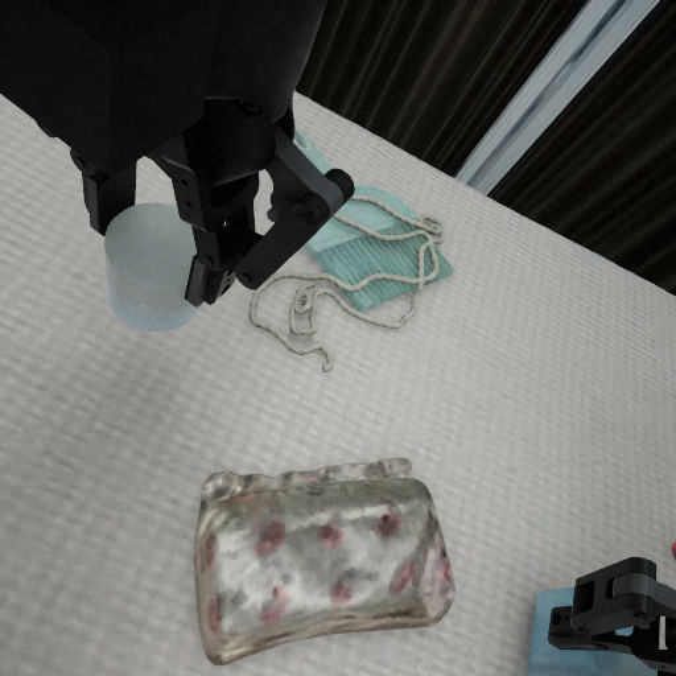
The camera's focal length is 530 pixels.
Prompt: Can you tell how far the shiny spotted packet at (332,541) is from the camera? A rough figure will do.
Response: 12 inches

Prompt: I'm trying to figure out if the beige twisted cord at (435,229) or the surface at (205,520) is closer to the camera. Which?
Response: The surface at (205,520)

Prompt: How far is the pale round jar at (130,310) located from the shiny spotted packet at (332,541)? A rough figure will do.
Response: 6 inches

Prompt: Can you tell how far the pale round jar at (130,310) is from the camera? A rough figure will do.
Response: 10 inches

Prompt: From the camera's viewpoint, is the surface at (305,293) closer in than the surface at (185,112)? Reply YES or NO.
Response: NO

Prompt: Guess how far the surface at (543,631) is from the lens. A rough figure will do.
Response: 13 inches

